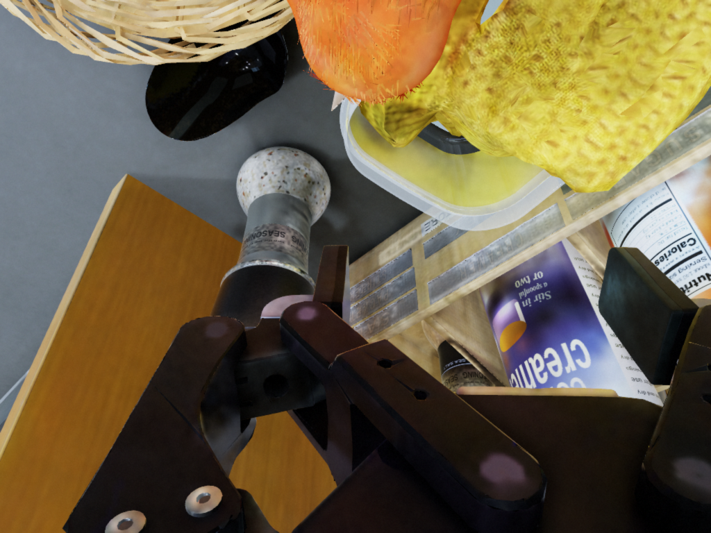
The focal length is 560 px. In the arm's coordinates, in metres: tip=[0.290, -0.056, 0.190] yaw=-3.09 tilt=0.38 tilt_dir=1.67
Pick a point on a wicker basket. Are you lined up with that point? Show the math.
Wicker basket: pixel (169, 19)
Spot straight below the gripper: (435, 76)
Gap right in the picture ~ -0.116 m
Gap up in the picture ~ 0.024 m
Picture right, in the arm's axes = (cos(yaw), sin(yaw)) = (cos(-3.09), sin(-3.09)) = (-0.999, -0.052)
Picture up, in the arm's axes = (-sin(yaw), cos(yaw)) = (0.052, -0.999)
Move = gap right * picture right + gap up * picture up = -0.116 * (-0.999, -0.052) + 0.024 * (0.052, -0.999) = (0.117, -0.018) m
Goal = tip + move = (0.290, -0.056) + (0.117, -0.018) = (0.407, -0.074) m
Length of the move = sqrt(0.117**2 + (-0.018)**2) = 0.118 m
Lined up (within 0.02 m)? 0.118 >= 0.02, so no
